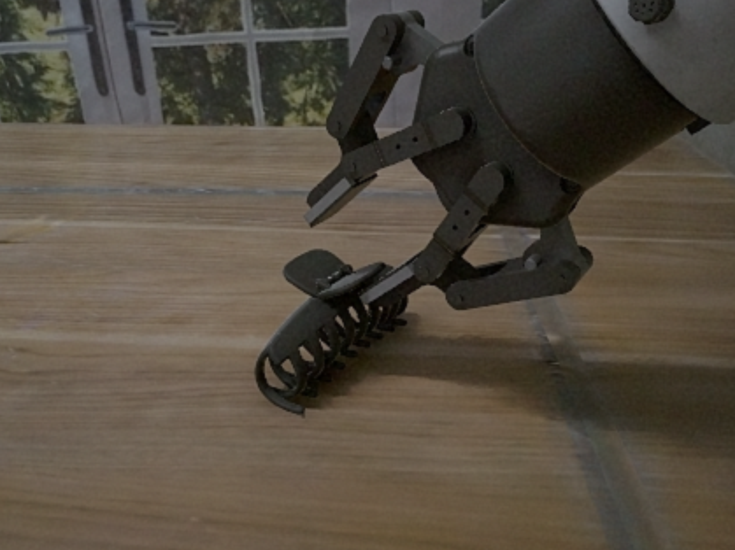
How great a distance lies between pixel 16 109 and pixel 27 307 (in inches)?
21.81

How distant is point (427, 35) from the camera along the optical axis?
287 millimetres

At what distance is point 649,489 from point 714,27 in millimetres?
183

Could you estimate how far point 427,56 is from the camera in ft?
0.938

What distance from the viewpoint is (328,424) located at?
0.328 metres

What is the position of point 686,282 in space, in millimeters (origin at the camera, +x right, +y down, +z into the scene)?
(208, 5, 470)

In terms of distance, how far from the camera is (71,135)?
81.8 centimetres

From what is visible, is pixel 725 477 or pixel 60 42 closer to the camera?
pixel 725 477

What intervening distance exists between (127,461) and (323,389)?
9.9 centimetres

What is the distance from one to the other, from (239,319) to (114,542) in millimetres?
174

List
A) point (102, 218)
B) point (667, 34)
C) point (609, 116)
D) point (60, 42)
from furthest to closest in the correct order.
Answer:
point (60, 42)
point (102, 218)
point (609, 116)
point (667, 34)

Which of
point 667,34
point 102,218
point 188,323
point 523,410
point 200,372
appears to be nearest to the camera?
point 667,34

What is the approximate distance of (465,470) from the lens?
11.85 inches

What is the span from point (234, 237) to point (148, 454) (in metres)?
0.253

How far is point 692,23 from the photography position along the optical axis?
0.652 feet

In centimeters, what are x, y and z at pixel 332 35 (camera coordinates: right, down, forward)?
(-4.1, -28.0, 82.8)

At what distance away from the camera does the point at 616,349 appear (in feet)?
1.288

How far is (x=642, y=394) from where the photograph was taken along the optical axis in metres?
0.353

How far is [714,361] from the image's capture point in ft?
1.254

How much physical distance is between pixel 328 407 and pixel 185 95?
629 millimetres

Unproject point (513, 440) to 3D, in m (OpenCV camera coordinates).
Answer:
(0.065, 0.074, 0.320)

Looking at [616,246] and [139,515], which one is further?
[616,246]
